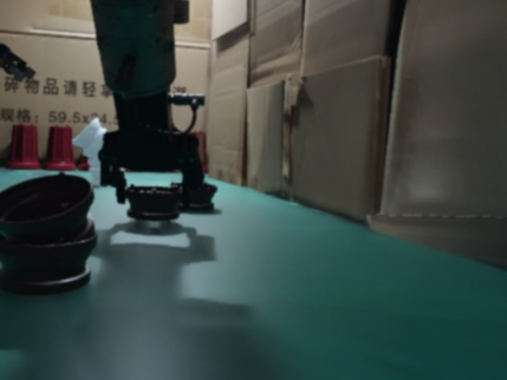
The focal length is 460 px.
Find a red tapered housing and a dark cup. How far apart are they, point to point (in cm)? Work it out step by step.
Red tapered housing: at (23, 148), depth ≈ 101.9 cm
Dark cup: at (142, 198), depth ≈ 44.0 cm
Gap across the image ≈ 31.9 cm
Depth gap = 101.9 − 44.0 = 57.9 cm
Total distance = √(gap across the image² + depth gap²) = √(31.9² + 57.9²) = 66.1 cm
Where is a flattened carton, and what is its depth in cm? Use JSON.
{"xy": [296, 58], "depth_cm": 68.2}
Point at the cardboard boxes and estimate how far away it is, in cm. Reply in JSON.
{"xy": [226, 132], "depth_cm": 92.3}
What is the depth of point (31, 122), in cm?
107.4
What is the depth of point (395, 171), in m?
0.47
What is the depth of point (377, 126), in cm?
48.5
